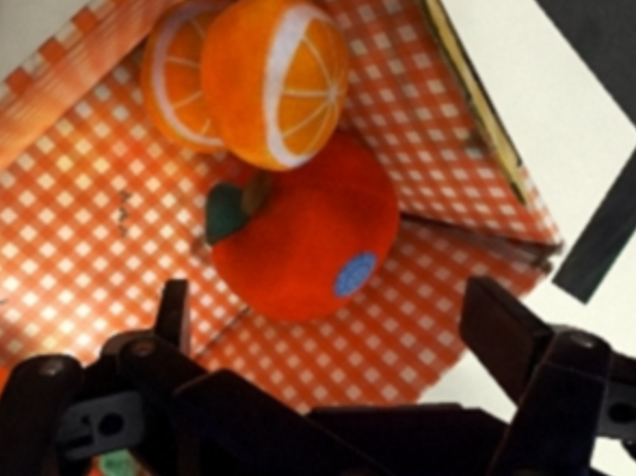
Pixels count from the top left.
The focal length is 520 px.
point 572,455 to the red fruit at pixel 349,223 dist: 11.7 centimeters
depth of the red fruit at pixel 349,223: 19.2 centimeters
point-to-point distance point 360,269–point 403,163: 5.5 centimeters
